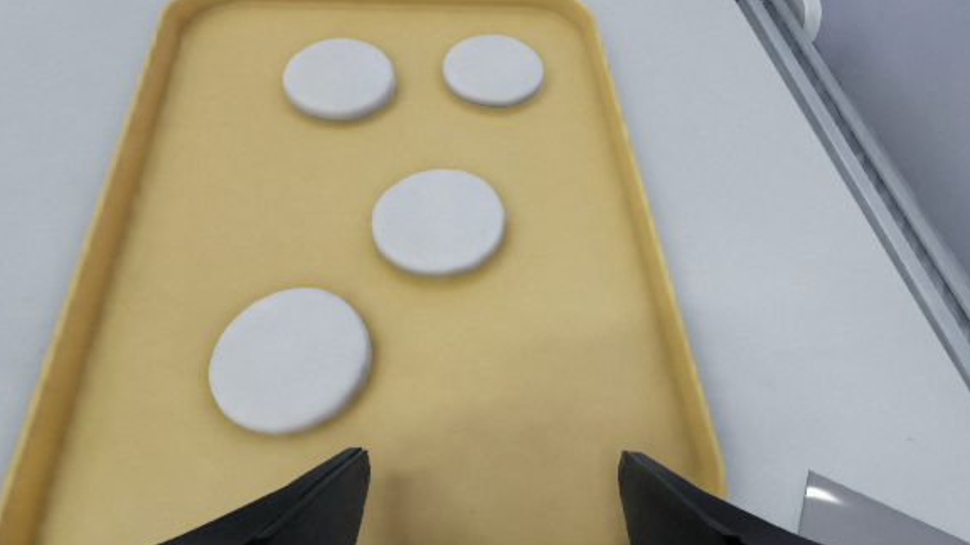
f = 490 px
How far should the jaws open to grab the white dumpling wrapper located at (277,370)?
5.5cm, roughly.
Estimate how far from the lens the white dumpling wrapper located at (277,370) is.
The white dumpling wrapper located at (277,370) sits about 17.1cm away.
